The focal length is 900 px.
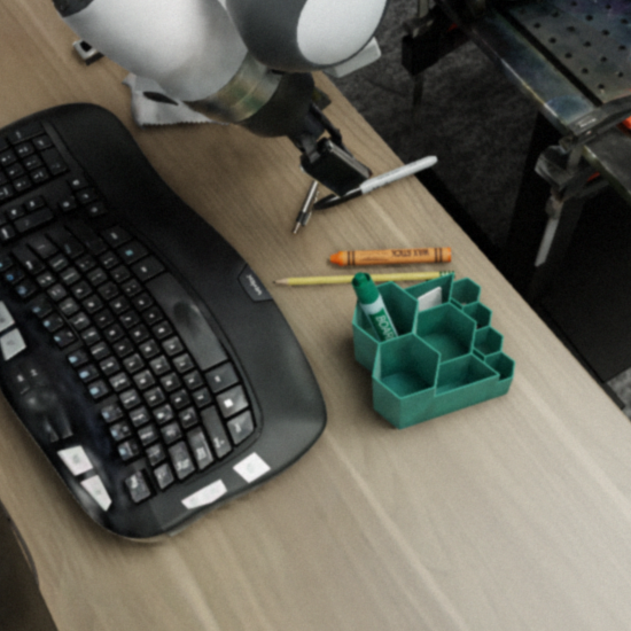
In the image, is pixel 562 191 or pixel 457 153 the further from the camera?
pixel 457 153

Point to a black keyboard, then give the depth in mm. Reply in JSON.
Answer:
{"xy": [115, 378], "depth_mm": 798}

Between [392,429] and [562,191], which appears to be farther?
[562,191]

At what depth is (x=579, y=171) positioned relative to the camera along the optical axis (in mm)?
939

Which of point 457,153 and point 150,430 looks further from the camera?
point 457,153

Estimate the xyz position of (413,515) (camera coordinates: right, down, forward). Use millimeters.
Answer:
(85, 173, 783)

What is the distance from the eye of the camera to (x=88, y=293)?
2.756ft

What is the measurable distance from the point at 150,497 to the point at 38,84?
1.696 ft

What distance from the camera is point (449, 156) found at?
5.897ft

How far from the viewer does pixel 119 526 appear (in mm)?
748

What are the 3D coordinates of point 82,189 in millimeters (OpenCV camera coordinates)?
(-237, -127, 901)

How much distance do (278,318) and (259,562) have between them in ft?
0.728

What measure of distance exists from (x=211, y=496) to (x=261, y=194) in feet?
1.064

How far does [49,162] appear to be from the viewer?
912mm

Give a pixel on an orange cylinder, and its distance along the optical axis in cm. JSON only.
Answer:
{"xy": [403, 257], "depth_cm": 86.9}

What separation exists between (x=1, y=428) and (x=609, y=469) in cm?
55.4

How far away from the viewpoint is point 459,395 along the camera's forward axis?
77.6 cm

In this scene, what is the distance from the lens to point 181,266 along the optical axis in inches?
33.93

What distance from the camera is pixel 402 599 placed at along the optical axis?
0.756 meters

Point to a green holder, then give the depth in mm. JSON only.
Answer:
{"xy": [446, 335], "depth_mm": 845}
